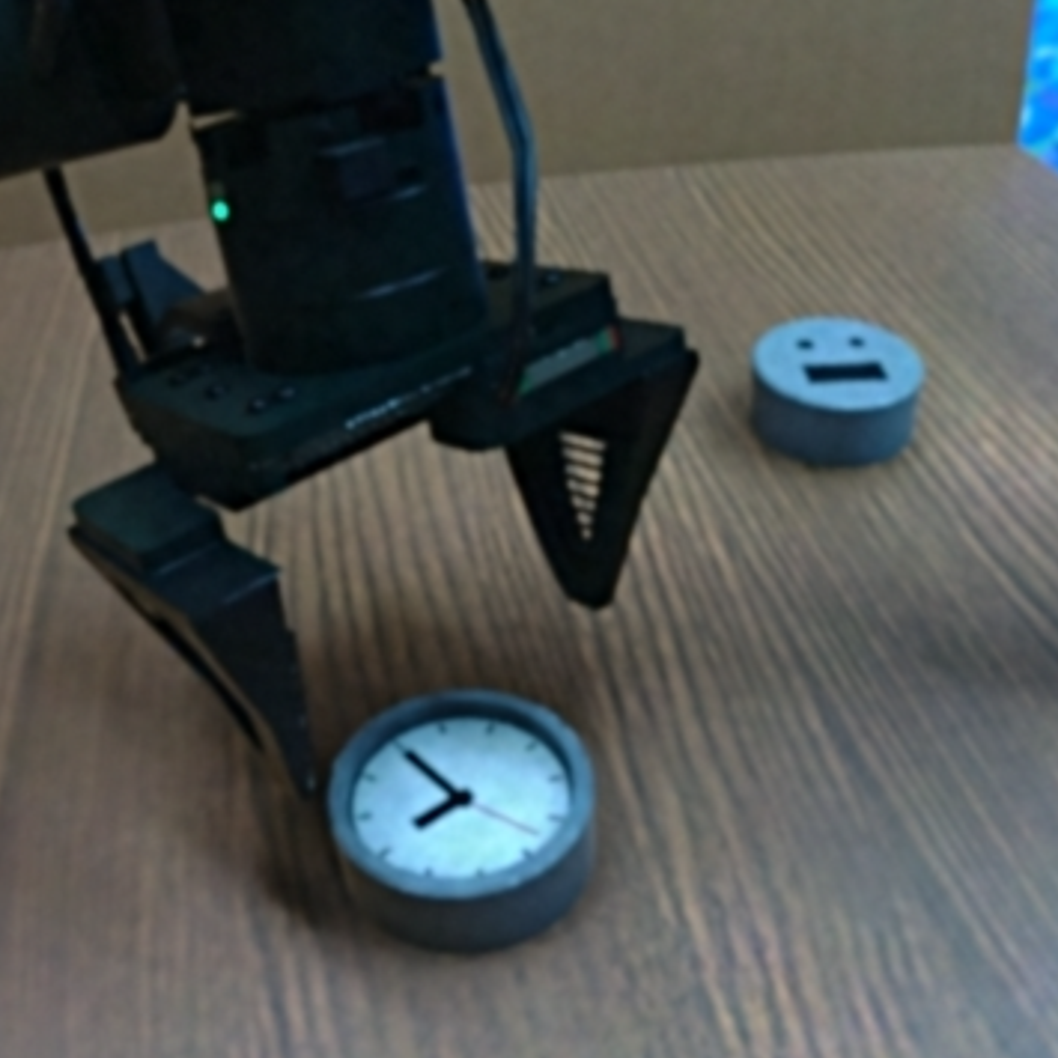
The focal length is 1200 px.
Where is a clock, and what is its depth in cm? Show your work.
Location: (487, 827)
Edge pixels: (327, 822), (593, 822)
Span in the image = 593 - 327 = 266 px
Physical span ≈ 7.3 cm
Distance from the camera = focal length * physical span / span in the image = 1200 * 7.3 / 266 = 32.9 cm
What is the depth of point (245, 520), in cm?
48.1
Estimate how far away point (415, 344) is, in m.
0.247
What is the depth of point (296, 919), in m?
0.321
